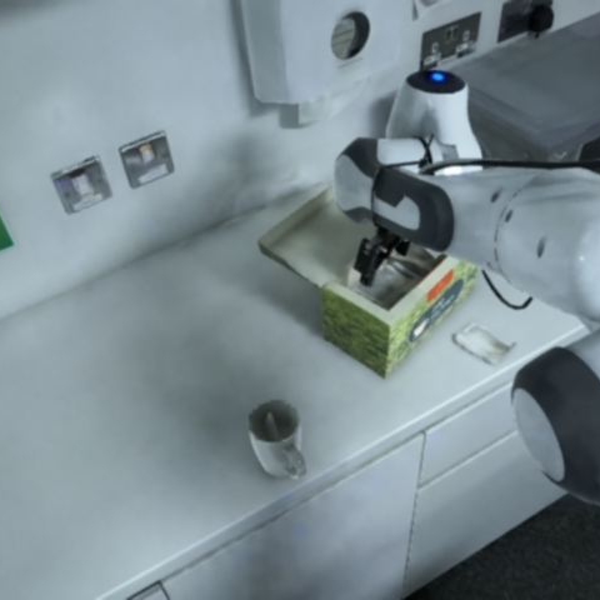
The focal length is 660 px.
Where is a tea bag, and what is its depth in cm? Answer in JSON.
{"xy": [484, 340], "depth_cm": 106.8}
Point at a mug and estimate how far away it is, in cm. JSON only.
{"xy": [288, 418], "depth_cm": 92.7}
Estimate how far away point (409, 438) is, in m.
1.041
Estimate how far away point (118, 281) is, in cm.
126.4
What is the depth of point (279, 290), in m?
1.201
